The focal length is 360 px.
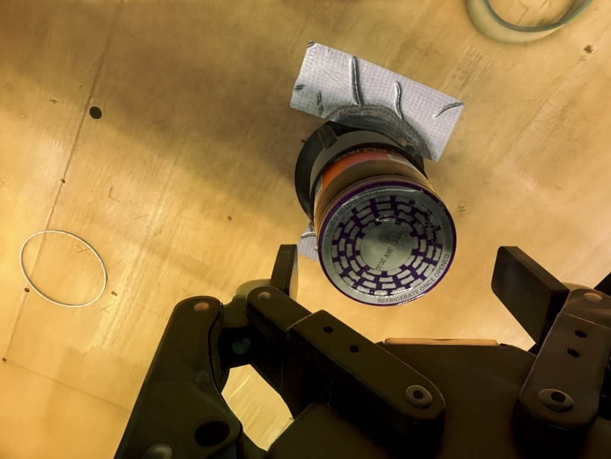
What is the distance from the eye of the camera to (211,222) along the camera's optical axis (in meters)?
0.32

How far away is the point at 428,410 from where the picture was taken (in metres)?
0.07

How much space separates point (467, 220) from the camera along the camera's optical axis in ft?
1.01

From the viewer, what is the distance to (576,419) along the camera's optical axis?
0.217 feet

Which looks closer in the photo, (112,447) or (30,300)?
(30,300)

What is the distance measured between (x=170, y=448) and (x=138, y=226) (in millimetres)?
290

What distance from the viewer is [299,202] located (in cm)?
30.9

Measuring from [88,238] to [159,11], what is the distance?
0.20 m

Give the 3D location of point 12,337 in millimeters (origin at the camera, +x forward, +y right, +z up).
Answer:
(379, -307, -113)

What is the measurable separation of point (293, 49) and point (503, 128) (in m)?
0.17

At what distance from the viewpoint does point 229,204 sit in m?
0.31

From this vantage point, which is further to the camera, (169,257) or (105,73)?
(169,257)

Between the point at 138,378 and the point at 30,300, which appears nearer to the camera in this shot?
the point at 30,300

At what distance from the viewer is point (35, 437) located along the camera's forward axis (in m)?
0.43

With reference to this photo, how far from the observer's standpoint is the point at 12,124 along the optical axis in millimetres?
295

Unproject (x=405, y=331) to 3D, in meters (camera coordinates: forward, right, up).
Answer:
(0.353, 0.097, -0.100)

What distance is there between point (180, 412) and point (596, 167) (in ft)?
1.13
